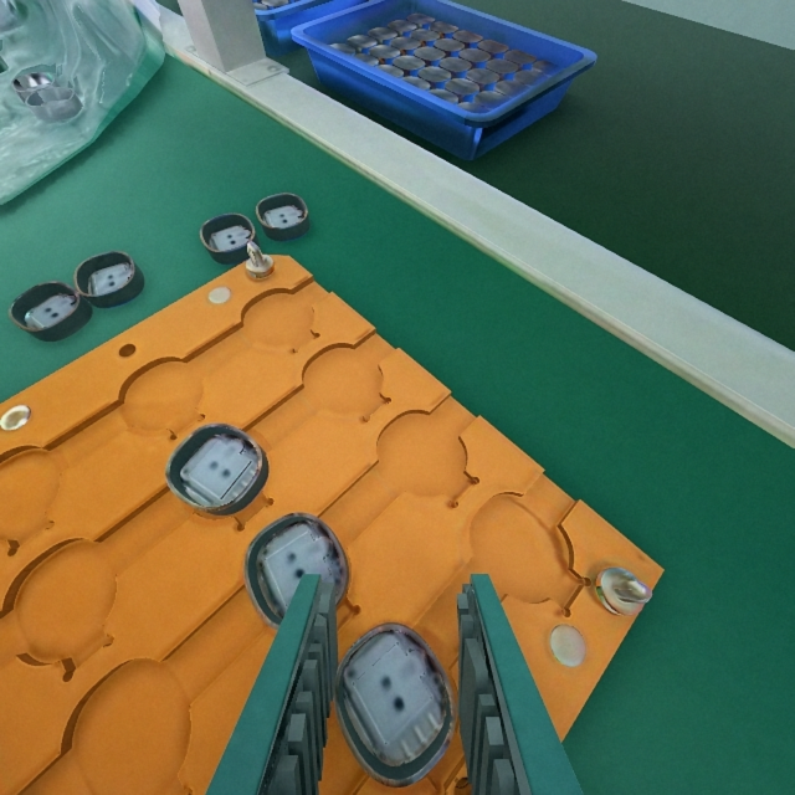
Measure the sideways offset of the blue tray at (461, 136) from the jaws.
0.050 m right
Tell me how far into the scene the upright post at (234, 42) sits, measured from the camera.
0.244 m
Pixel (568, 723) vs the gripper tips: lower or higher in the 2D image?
lower
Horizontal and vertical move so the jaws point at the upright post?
0.114 m left / 0.252 m up
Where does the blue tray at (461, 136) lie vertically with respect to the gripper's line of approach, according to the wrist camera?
0.201 m up
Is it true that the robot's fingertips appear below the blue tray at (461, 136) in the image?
yes
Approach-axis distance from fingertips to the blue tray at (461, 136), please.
0.243 m
